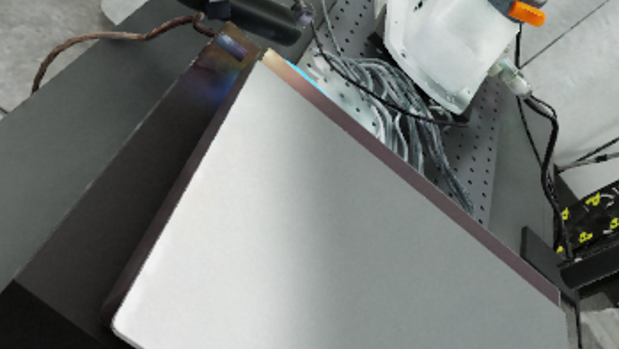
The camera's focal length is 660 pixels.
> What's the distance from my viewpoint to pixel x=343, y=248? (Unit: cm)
43.2
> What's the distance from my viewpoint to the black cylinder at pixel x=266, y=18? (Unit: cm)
63.7
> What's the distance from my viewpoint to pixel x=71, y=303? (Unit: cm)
34.4
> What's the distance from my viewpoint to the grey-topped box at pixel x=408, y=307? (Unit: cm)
44.5
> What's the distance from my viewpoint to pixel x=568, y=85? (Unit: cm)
131.7
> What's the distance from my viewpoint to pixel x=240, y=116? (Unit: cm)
43.2
